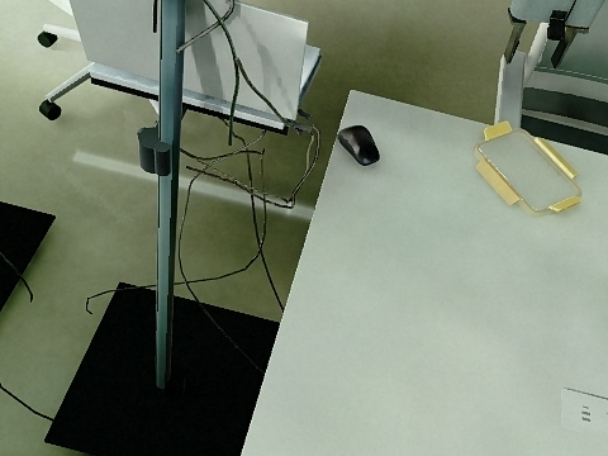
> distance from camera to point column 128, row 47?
1.13 metres from the camera.
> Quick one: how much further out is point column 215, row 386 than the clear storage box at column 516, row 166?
About 0.43 metres further away.
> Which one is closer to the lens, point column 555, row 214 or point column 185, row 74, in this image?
Point column 185, row 74, it seems.
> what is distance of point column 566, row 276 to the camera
1.25 metres or so.
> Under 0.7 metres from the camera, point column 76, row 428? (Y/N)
N
